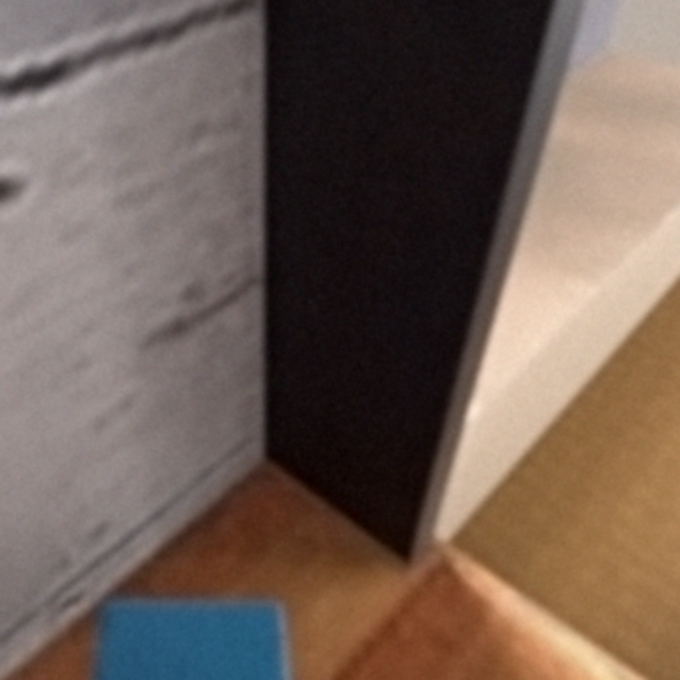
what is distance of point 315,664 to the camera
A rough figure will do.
Roughly 16 centimeters
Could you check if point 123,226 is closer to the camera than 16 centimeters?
Yes
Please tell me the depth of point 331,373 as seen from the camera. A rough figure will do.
Roughly 16 centimeters
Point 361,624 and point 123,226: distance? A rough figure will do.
Roughly 11 centimeters
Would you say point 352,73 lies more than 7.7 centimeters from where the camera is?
Yes
